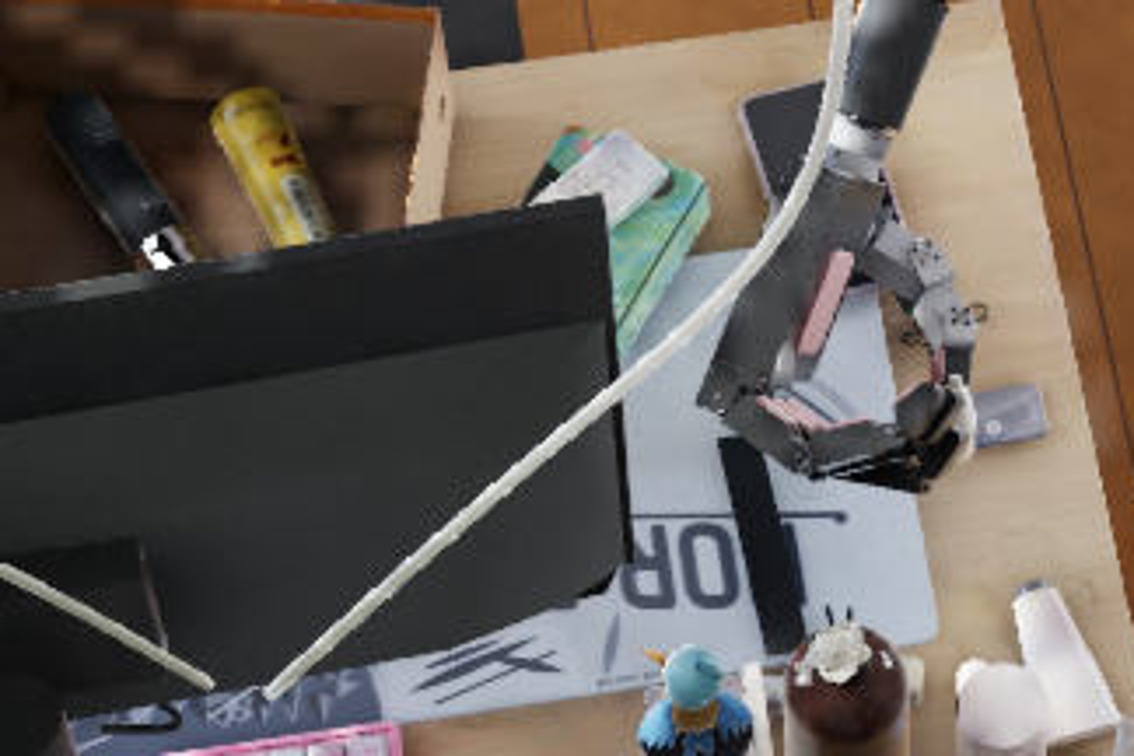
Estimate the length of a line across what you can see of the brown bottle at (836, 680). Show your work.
Real size ~ 7.1 cm
Endpoints: (784, 680), (906, 680)
Size in the image = 906 - 784 = 122 px
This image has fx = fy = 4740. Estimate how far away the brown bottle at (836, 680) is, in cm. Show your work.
Depth = focal length * real size / size in the image = 4740 * 7.1 / 122 = 275.9 cm
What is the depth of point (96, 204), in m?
3.037
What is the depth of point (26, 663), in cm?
237.5
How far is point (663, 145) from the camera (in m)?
3.109
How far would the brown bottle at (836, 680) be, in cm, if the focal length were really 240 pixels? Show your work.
Depth = focal length * real size / size in the image = 240 * 7.1 / 122 = 14.0 cm
